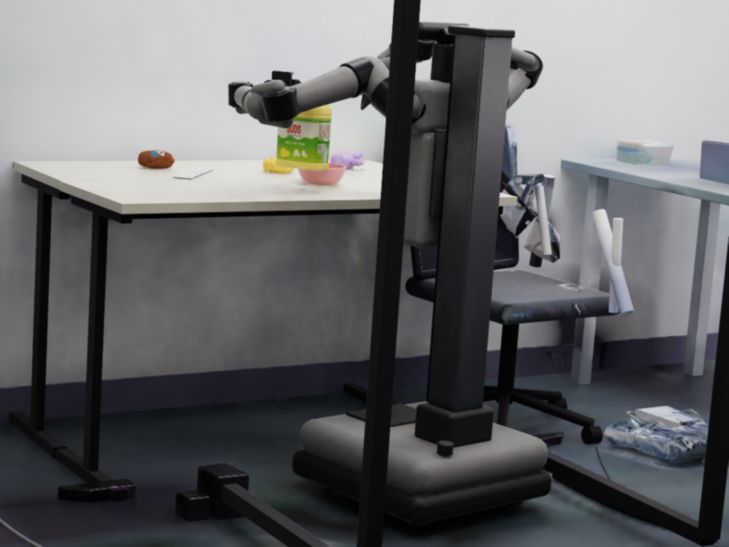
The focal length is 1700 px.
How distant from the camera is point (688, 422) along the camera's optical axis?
493.1 cm

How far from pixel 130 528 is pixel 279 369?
4.422ft

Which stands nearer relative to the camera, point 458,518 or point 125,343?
point 458,518

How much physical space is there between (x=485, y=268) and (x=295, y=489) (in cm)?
78.1

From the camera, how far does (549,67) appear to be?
5675 millimetres

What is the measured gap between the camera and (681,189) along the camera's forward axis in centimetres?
524.4

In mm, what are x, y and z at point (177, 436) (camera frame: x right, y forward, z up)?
(-532, 4841, -463)

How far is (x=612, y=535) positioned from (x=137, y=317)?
1607 millimetres

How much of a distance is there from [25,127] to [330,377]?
1.309 metres

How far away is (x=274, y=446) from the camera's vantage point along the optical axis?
4.799m

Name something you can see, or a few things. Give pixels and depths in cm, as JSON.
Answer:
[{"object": "brown plush toy", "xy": [165, 159], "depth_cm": 476.7}, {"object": "purple plush toy", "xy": [336, 158], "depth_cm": 505.3}]

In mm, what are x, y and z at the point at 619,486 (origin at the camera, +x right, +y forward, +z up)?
(650, 4336, -542)

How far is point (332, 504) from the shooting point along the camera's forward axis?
14.177 feet

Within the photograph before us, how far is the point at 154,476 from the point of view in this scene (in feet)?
14.623

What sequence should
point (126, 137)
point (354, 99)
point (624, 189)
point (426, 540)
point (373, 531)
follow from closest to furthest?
1. point (373, 531)
2. point (426, 540)
3. point (126, 137)
4. point (354, 99)
5. point (624, 189)

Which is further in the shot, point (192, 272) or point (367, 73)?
point (192, 272)

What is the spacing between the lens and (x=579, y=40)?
225.23 inches

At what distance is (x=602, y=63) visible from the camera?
5791 mm
